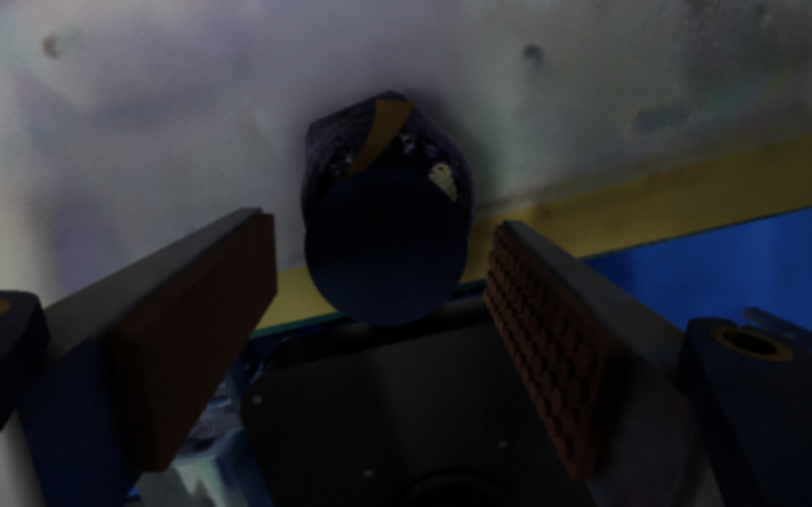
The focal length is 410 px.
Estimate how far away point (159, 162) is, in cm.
11.4
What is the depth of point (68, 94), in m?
0.109
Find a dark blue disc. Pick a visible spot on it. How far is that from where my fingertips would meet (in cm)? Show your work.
Where the fingertips would meet: pixel (382, 255), depth ≈ 10.1 cm
Dark blue disc: pixel (403, 230), depth ≈ 10.6 cm
Forward = object depth − fingertip depth = 10.6 − 10.1 = 0.5 cm
Right of the fingertips ≈ 0.5 cm
Down from the fingertips ≈ -0.6 cm
Total distance = √(forward² + right² + down²) = √(0.5² + 0.5² + (-0.6)²) = 0.9 cm
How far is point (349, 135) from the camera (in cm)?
10.5
